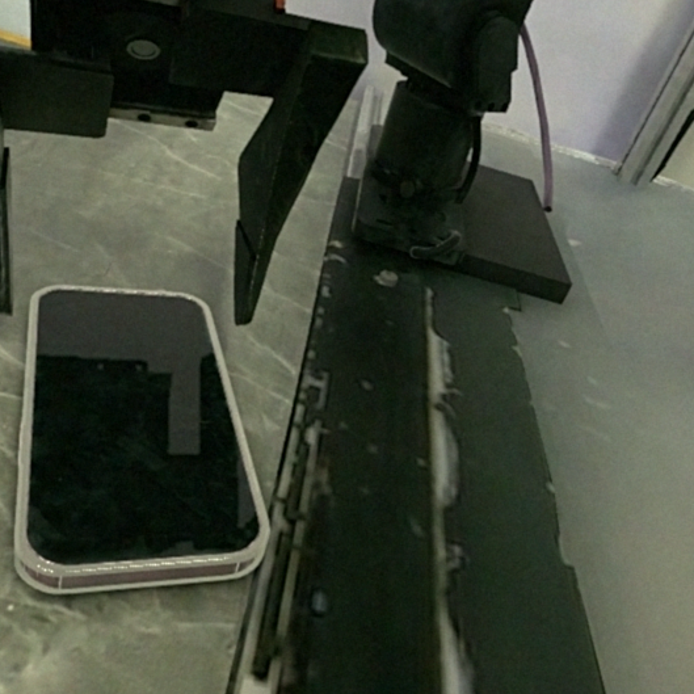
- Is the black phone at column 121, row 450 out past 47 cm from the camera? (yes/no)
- no
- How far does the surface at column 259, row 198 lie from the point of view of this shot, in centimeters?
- around 28.9 cm
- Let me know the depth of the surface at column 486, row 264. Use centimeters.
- around 44.0 cm
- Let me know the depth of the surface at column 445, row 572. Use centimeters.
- around 25.0 cm
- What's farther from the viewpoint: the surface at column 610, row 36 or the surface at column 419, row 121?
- the surface at column 610, row 36
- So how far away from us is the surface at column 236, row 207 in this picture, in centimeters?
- around 44.0 cm
